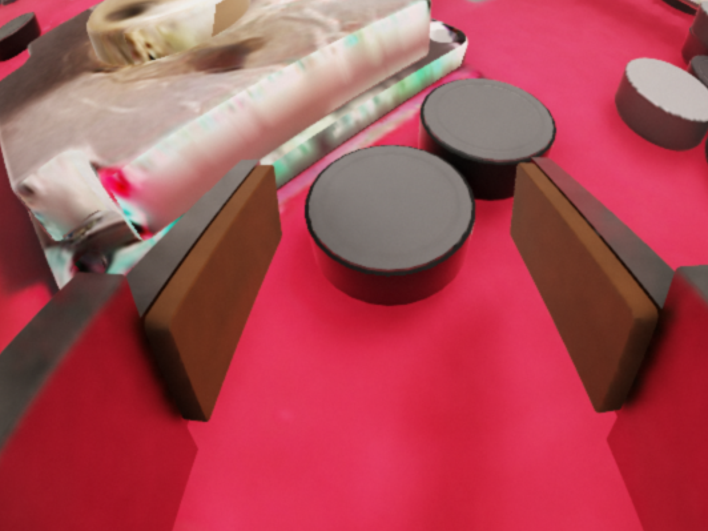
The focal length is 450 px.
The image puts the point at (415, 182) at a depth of 9 centimetres.
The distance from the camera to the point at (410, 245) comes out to 8 centimetres.
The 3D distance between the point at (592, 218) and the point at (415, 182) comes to 4 centimetres.
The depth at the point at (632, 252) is 5 centimetres.
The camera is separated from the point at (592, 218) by 5 centimetres.
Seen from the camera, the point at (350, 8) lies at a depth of 10 centimetres.
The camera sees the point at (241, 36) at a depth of 10 centimetres.
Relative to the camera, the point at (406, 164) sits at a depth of 9 centimetres.
